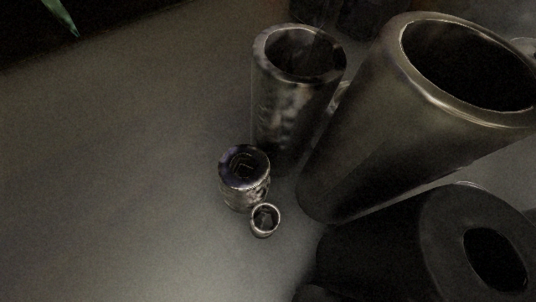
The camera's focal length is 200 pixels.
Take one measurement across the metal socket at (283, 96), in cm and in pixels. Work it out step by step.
Actual size ~ 2.5 cm
Edge pixels: (251, 80), (322, 116)
Size in pixels = sqrt((322 - 251)**2 + (116 - 80)**2) = 80 px
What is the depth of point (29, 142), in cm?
10.2
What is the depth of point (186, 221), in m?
0.091
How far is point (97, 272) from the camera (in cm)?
7.9
